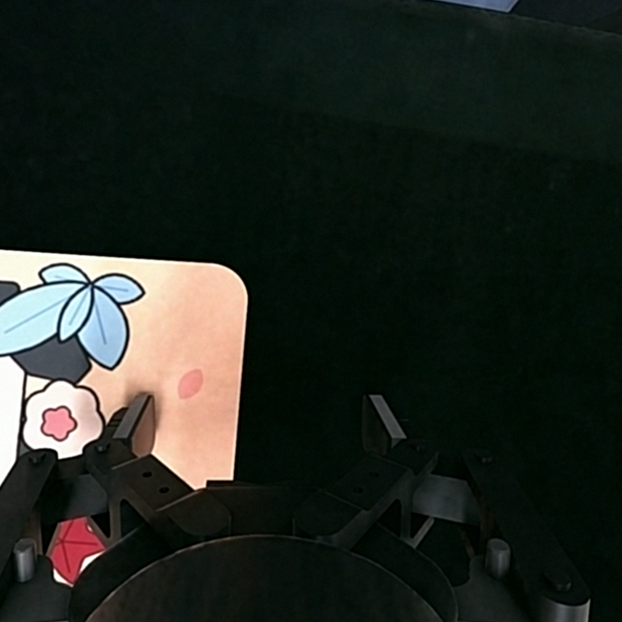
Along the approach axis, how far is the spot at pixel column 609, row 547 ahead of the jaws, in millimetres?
The approach depth from the fingertips to the spot at pixel column 609, row 547 is about 24 millimetres.

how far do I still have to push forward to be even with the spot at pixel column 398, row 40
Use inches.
The remaining forward travel before the fingers are even with the spot at pixel column 398, row 40 is 0.4 inches.

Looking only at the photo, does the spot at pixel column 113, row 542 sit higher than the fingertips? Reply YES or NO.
NO.

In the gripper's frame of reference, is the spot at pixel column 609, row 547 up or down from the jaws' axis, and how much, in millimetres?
The gripper's vertical error to the spot at pixel column 609, row 547, expressed in its own frame, is 83 millimetres down.

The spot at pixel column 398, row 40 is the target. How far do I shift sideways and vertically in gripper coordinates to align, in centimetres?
The sideways and vertical offset from the gripper's axis to the spot at pixel column 398, row 40 is 5.6 centimetres to the right and 15.2 centimetres up.

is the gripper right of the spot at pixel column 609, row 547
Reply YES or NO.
NO

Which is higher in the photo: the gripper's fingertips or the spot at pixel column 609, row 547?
The gripper's fingertips are higher in the photo.

